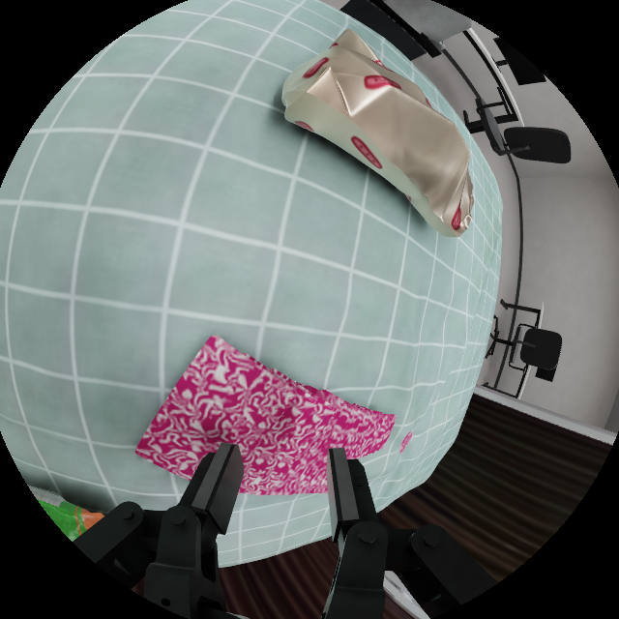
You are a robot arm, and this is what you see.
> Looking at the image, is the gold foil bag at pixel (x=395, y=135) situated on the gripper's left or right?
Relative to the end effector, the gold foil bag at pixel (x=395, y=135) falls on the right.
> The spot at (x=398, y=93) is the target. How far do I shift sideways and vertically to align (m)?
The in-plane displacement between the gripper axis and the spot at (x=398, y=93) amounts to 0.053 m to the right and 0.167 m up.
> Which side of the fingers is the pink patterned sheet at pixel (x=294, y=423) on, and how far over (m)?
The off-center distance of the pink patterned sheet at pixel (x=294, y=423) from the gripper centerline is 0.003 m to the right.
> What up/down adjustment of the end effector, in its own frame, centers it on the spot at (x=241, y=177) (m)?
The TCP, moving up or down in the end effector's frame to center on the spot at (x=241, y=177), needs to go 0.125 m up.
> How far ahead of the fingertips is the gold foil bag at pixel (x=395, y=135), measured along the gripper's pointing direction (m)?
The forward offset of the gold foil bag at pixel (x=395, y=135) from the gripper's fingertips along the approach axis is 0.034 m.
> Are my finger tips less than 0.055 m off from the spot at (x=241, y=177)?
No
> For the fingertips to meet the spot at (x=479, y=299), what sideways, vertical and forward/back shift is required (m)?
To touch the spot at (x=479, y=299), the robot must shift its gripper 0.245 m to the right, 0.045 m up and 0.187 m forward.
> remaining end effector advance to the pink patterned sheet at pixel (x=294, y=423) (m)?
Counting only the direction the gripper points, the pink patterned sheet at pixel (x=294, y=423) is ahead of the jaw tips by 0.041 m.
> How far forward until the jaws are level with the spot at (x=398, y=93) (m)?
Along the tool axis, the spot at (x=398, y=93) sits beyond the tool tip by 0.020 m.
